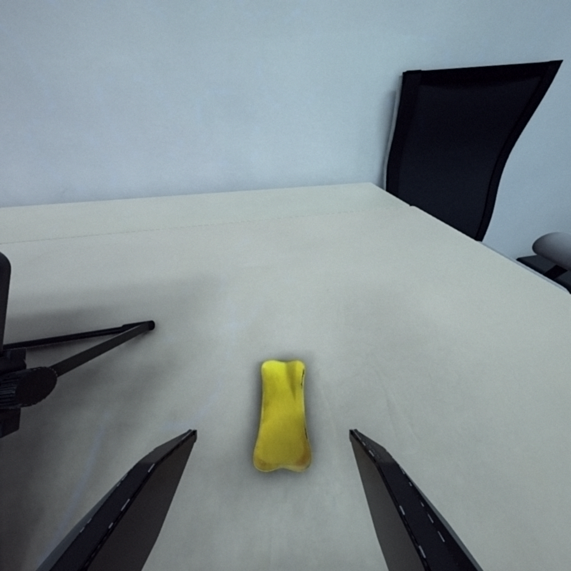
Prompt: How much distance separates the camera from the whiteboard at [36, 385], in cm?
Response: roughly 8.9 cm

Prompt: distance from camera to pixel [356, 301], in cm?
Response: roughly 22.1 cm

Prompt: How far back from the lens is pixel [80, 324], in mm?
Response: roughly 201 mm

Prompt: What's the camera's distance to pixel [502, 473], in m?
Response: roughly 0.117 m

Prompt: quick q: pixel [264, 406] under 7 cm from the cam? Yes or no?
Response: no

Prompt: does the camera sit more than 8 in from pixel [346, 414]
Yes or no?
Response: no

